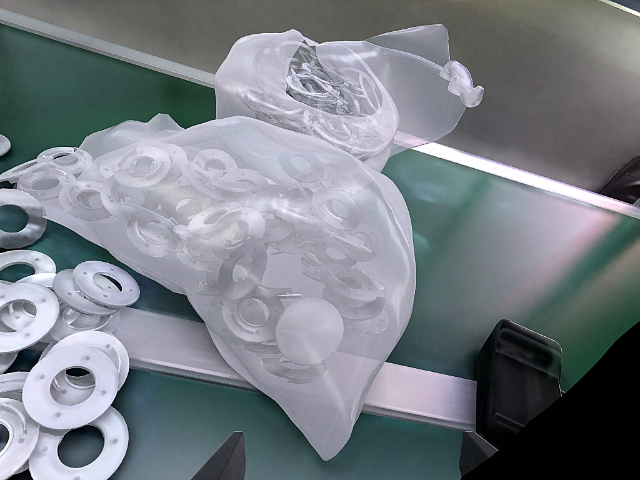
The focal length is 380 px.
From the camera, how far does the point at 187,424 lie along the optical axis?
0.780 feet

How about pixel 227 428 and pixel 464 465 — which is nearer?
pixel 464 465

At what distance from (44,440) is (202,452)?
3.25 inches

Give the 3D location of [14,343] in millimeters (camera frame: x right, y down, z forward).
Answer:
(-177, 60, 221)

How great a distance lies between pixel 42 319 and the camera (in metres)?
0.232

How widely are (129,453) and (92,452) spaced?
1.9 cm

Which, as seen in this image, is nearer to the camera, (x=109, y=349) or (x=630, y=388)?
(x=630, y=388)

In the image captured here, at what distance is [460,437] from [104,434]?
0.240 meters

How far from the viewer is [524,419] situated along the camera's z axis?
277mm

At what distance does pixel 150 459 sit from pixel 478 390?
245 millimetres

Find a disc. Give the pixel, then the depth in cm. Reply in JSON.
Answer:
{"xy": [41, 395], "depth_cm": 20.4}

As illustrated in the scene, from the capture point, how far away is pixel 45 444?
19.8cm

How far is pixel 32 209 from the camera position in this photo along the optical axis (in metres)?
0.298

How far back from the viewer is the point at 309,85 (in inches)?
16.59

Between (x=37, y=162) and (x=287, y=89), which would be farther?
(x=287, y=89)

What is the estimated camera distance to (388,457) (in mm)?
259

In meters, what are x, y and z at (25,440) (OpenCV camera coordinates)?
(-0.149, 0.102, 0.193)

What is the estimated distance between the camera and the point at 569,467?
15 mm
